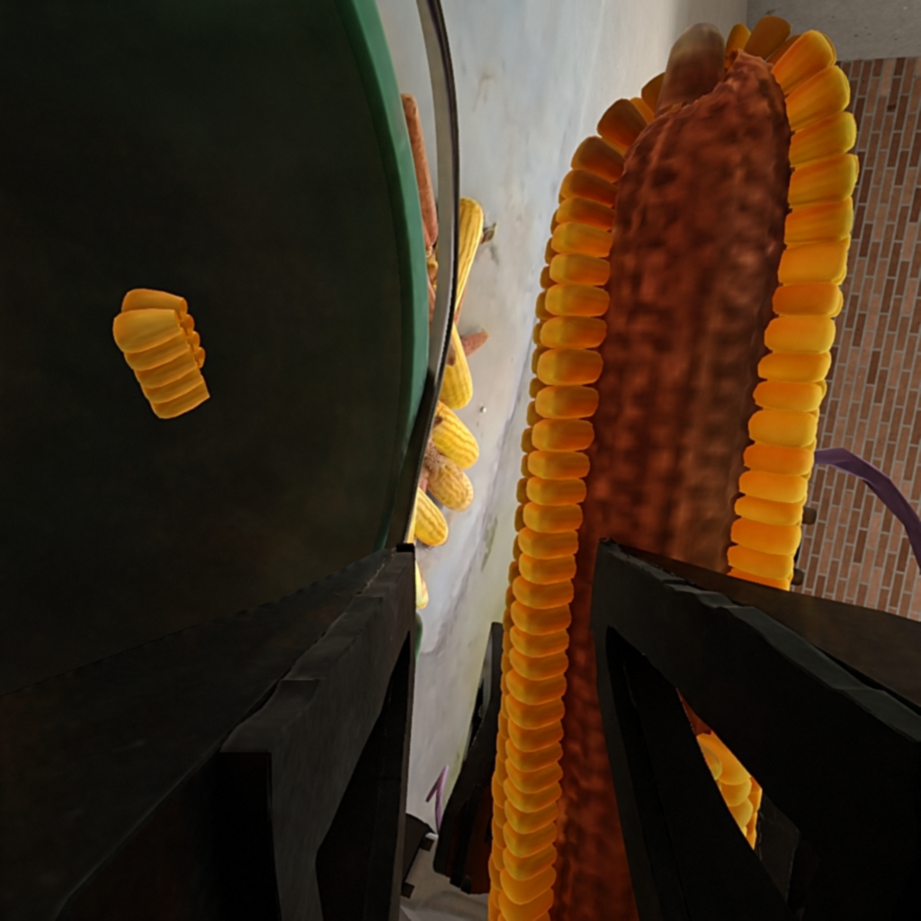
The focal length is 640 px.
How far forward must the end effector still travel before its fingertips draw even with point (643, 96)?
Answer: 4.6 centimeters ahead.
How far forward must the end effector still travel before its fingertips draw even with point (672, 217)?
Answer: 2.0 centimeters ahead.
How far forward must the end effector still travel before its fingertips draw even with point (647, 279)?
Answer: 1.9 centimeters ahead.
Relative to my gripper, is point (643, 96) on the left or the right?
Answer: Right!
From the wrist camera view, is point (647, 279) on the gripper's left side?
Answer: no
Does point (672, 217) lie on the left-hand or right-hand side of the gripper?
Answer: Confirmed: right.
